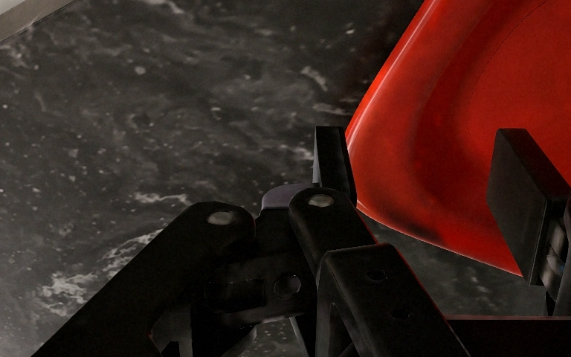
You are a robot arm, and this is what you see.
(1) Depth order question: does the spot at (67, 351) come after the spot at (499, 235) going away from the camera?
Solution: No.
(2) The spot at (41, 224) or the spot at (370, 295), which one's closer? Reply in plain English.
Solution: The spot at (370, 295) is closer to the camera.
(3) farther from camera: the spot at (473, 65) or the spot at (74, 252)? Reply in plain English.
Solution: The spot at (74, 252), I'd say.
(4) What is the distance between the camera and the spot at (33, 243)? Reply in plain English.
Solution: It's 10.5 inches away.
